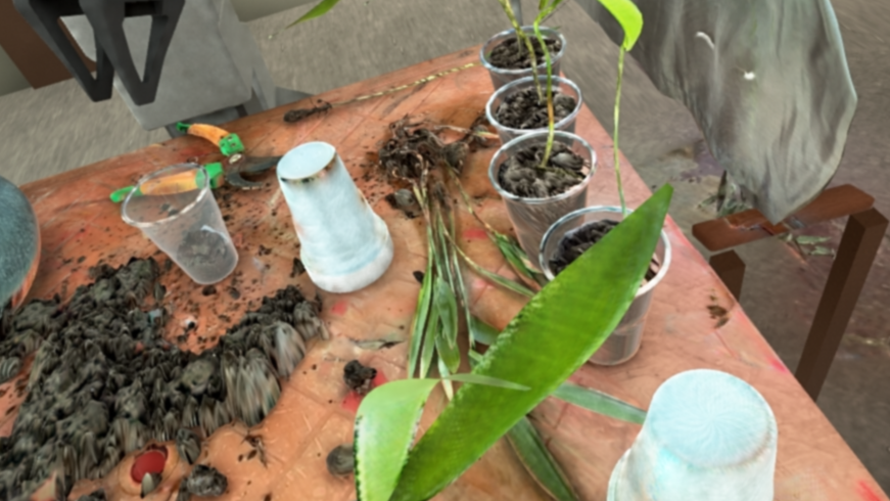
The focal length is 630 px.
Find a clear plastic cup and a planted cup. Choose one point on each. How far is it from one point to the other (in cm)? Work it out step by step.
Clear plastic cup: at (171, 193), depth ~ 53.6 cm
Planted cup: at (546, 176), depth ~ 42.6 cm
Difference in the image plane ~ 30.0 cm
Depth difference = 53.6 - 42.6 = 11.0 cm
Total distance = sqrt(difference in the image plane**2 + depth difference**2) = sqrt(30.0**2 + 11.0**2) = 32.0 cm
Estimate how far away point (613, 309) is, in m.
0.16
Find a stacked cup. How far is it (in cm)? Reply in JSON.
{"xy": [664, 493], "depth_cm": 24.5}
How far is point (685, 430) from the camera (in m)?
0.23
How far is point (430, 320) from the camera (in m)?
0.45
